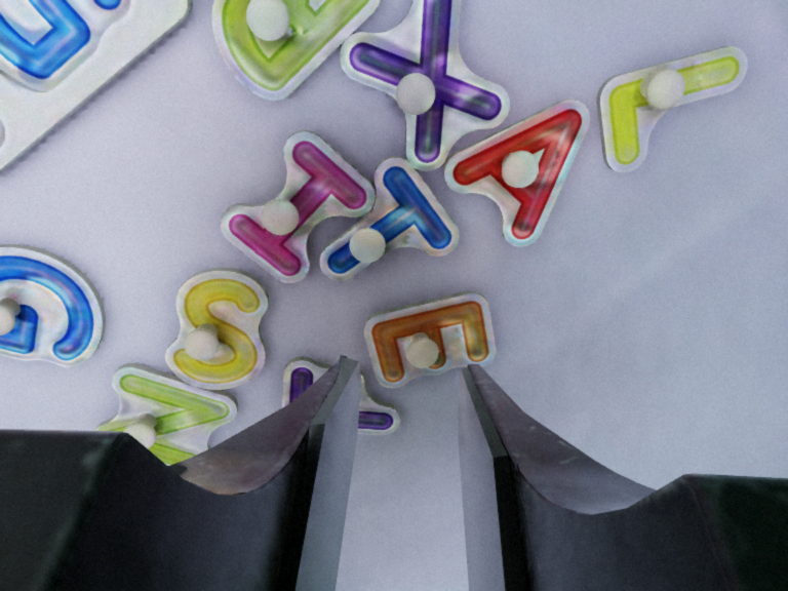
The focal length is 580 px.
<question>left or right of the jaws: the surface at 168,382
Use a full sentence.</question>
<answer>Relative to the gripper, the surface at 168,382 is on the left.</answer>
<question>How far to the left or right of where the gripper is pointing is the surface at 192,16? Use a full sentence.</question>
<answer>The TCP must translate sideways to align with the surface at 192,16, by 63 mm to the left.</answer>
<question>To grab the surface at 356,10, do I steer left or right? Use a full sentence.</question>
<answer>Relative to my fingers, the surface at 356,10 is on my left.</answer>
<question>I'd like the distance from the camera to the surface at 168,382. Use a full sentence.</question>
<answer>The depth of the surface at 168,382 is 204 mm.</answer>
<question>Tell me the distance between the camera and the surface at 192,16. Use a full sentence.</question>
<answer>The surface at 192,16 appears at a camera distance of 161 mm.</answer>
